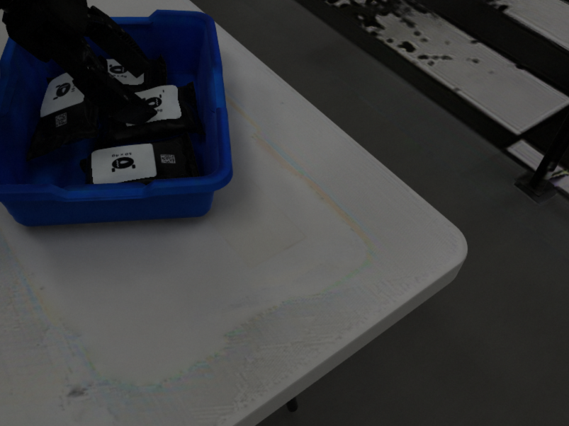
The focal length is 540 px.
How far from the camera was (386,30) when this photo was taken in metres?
2.359

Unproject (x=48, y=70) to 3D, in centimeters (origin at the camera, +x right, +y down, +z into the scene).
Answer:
(-30.2, -18.4, 71.7)

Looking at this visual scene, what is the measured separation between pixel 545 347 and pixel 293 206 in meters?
1.073

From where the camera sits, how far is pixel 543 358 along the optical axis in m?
1.354

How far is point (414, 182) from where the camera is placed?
1744 millimetres

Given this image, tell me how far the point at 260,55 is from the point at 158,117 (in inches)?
63.08

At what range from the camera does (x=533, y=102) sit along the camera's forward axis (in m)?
2.098

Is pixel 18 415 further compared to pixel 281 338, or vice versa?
pixel 281 338

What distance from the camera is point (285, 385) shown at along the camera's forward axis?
0.475 metres

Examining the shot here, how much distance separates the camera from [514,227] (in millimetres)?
1646

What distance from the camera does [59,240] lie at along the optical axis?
22.05 inches

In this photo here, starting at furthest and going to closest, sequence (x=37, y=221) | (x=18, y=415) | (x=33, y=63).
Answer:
(x=33, y=63) > (x=37, y=221) > (x=18, y=415)

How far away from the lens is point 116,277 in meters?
0.536

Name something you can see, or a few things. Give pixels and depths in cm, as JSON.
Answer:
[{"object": "black packet", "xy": [74, 118], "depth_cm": 60.3}]

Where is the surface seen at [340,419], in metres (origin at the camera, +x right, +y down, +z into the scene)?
(0.126, 0.465, 1.219)

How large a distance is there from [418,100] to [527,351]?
104.4 centimetres

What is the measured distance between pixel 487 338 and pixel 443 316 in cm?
12.2
